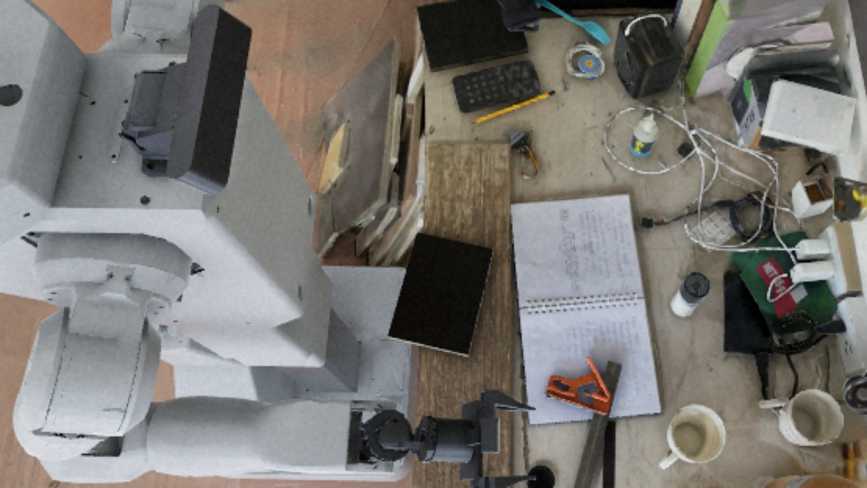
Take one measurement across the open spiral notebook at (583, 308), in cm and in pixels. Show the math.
Real size ≈ 22.6 cm
Endpoints: (517, 316), (644, 302)
Apparent size = √((644 − 517)² + (316 − 302)²) = 128 px
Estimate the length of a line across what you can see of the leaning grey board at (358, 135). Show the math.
Real size ≈ 43.3 cm
Endpoints: (354, 226), (362, 69)
Apparent size = √((362 − 354)² + (226 − 69)²) = 157 px
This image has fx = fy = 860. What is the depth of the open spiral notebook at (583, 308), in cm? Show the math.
Depth = focal length × real size / apparent size = 860 × 22.6 / 128 = 151.8 cm
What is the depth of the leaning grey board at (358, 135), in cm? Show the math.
Depth = focal length × real size / apparent size = 860 × 43.3 / 157 = 237.2 cm
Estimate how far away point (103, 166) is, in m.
0.843
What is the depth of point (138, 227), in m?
0.844
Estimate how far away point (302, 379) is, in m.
1.907
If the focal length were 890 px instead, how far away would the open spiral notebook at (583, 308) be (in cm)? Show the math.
Depth = focal length × real size / apparent size = 890 × 22.6 / 128 = 157.1 cm
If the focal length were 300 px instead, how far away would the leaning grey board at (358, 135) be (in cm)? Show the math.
Depth = focal length × real size / apparent size = 300 × 43.3 / 157 = 82.7 cm
